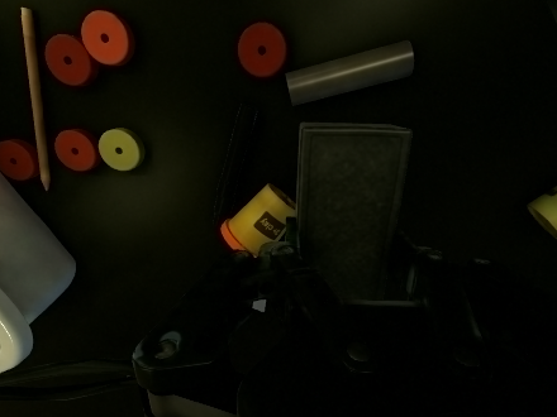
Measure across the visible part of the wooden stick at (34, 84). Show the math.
Physical span ~ 15.0 cm
Endpoints: (26, 7), (46, 190)
Span in the image = sqrt((46 - 26)**2 + (190 - 7)**2) = 184 px
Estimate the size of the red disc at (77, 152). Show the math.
Physical span ~ 3.7 cm
Endpoints: (73, 129), (81, 171)
Span in the image = sqrt((81 - 73)**2 + (171 - 129)**2) = 43 px
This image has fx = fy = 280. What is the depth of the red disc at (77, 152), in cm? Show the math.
Depth = focal length * physical span / span in the image = 280 * 3.7 / 43 = 24.1 cm
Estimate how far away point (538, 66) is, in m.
0.21
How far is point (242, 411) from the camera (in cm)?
6.2
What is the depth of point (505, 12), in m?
0.20
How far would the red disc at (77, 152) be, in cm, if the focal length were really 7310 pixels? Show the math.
Depth = focal length * physical span / span in the image = 7310 * 3.7 / 43 = 629.0 cm
